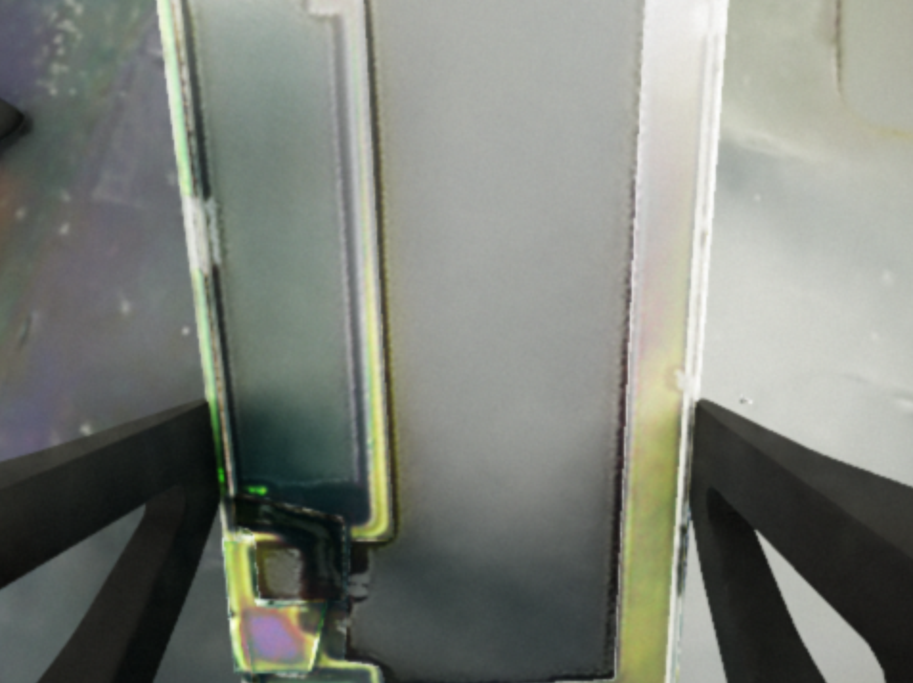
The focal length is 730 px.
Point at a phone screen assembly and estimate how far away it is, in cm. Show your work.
Position in the image: (393, 412)
Opposite edges: (189, 258), (707, 263)
Apparent size = √((707 - 189)² + (263 - 258)²) = 518 px
Actual size ≈ 7.6 cm
Distance from the camera = focal length · actual size / apparent size = 730 · 7.6 / 518 = 10.7 cm
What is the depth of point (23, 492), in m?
0.07
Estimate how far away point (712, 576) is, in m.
0.10
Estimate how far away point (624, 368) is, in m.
0.11
